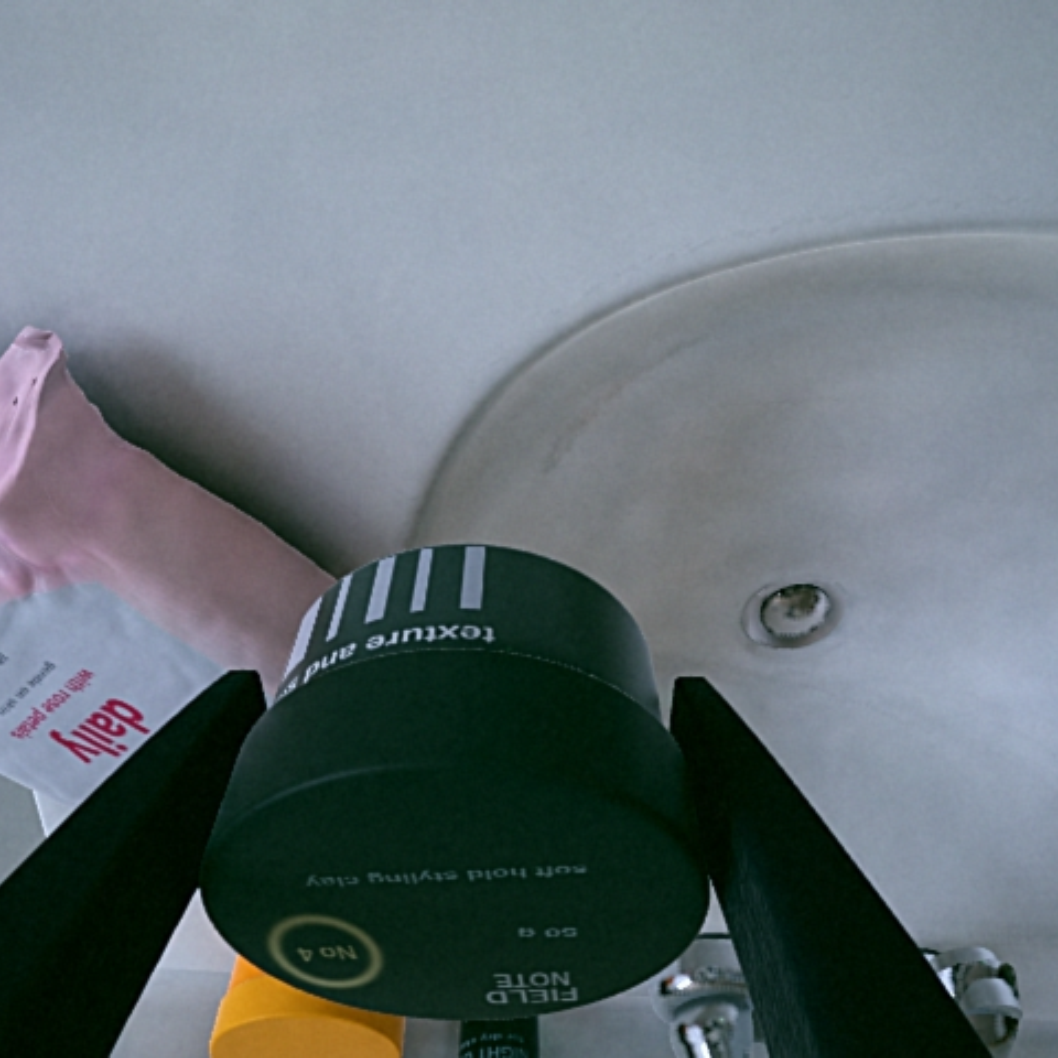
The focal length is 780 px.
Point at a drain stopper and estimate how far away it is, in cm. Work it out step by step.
Position in the image: (810, 611)
Edge pixels: (760, 610), (828, 610)
Apparent span = 828 - 760 = 68 px
Real span ≈ 3.5 cm
Depth = focal length × real span / apparent span = 780 × 3.5 / 68 = 40.1 cm
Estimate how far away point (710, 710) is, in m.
0.125
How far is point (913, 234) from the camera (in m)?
0.169
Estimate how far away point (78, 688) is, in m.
0.178
